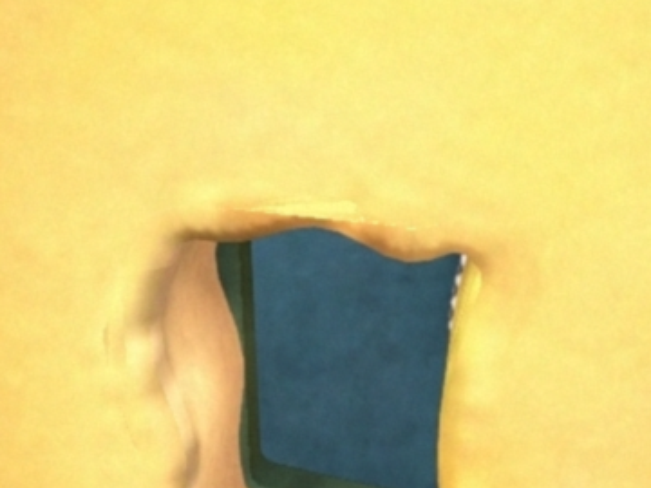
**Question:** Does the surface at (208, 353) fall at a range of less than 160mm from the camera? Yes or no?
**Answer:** Yes.

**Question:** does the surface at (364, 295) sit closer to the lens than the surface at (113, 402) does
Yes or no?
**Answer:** No.

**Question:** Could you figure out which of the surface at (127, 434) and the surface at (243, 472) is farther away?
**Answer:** surface at (243, 472)

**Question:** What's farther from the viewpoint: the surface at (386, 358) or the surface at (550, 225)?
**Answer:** surface at (386, 358)

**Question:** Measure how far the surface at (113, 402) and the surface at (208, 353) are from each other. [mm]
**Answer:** 15

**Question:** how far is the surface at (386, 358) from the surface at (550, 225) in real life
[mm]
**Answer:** 195

